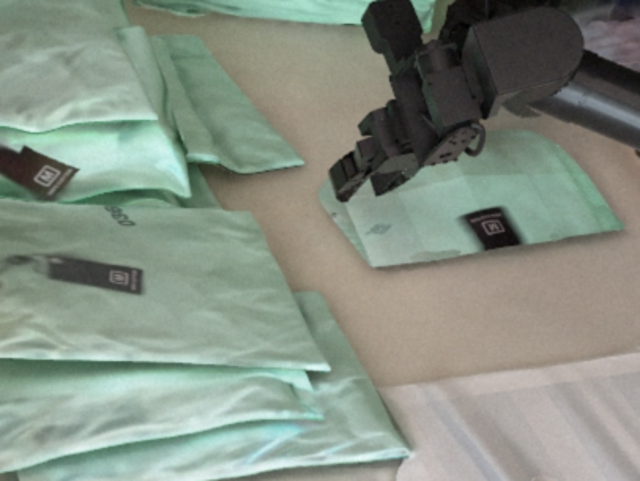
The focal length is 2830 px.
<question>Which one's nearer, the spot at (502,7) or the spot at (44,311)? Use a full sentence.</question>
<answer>Of the spot at (502,7) and the spot at (44,311), the camera is closer to the spot at (44,311).</answer>
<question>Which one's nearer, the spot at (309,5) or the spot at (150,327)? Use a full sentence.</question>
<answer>Of the spot at (309,5) and the spot at (150,327), the camera is closer to the spot at (150,327).</answer>
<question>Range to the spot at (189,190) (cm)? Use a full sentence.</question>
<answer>Relative to the camera, the spot at (189,190) sits at a depth of 299 centimeters.</answer>
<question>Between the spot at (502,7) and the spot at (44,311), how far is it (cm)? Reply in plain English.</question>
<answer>Straight-line distance, the spot at (44,311) to the spot at (502,7): 82 centimeters.</answer>
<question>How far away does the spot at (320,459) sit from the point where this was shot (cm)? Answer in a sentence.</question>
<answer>The distance between the camera and the spot at (320,459) comes out to 269 centimeters.</answer>
